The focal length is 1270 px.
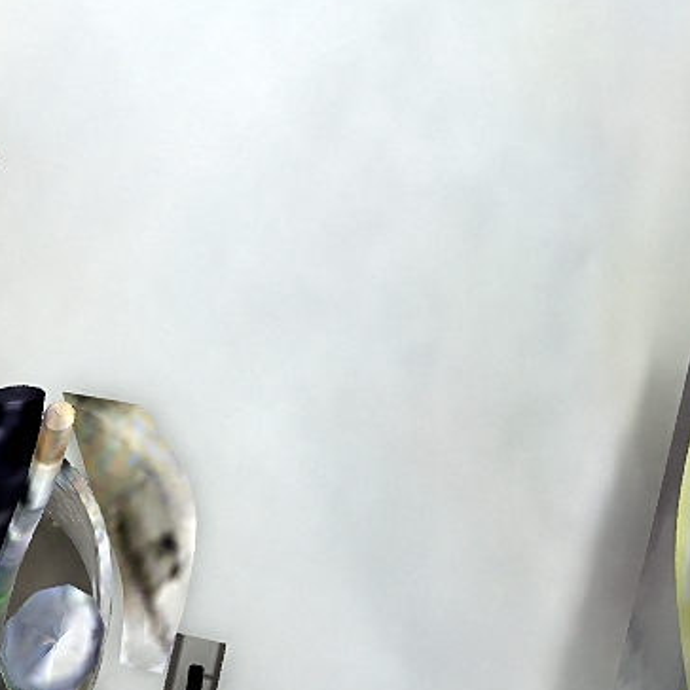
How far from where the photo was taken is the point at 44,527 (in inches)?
15.48

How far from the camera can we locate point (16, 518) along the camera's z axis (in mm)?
329

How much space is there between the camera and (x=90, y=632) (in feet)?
0.972

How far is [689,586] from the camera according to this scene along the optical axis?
308 mm

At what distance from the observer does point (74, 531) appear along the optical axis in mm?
362

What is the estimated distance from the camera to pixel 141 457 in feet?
1.319

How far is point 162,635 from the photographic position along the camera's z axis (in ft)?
1.294
